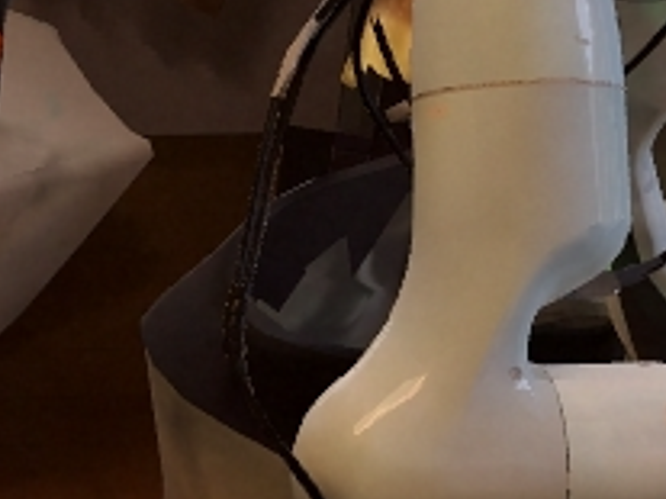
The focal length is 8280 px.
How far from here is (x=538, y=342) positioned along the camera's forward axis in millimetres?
5505

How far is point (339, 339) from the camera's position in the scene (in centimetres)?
572.0

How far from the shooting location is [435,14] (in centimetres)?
424.2

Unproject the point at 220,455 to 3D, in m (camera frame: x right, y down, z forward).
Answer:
(-0.076, 0.139, 5.582)

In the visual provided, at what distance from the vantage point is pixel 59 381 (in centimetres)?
610.5

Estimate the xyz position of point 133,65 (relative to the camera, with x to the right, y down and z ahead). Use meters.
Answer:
(-0.152, -0.140, 6.330)

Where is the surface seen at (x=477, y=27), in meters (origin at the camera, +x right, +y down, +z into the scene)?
(0.074, -0.113, 4.225)

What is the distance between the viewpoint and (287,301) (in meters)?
5.646

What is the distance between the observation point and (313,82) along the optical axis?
20.930 ft

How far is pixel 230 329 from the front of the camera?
419.4 centimetres

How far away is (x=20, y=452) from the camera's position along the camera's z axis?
6028 millimetres

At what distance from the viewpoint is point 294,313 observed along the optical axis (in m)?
5.656
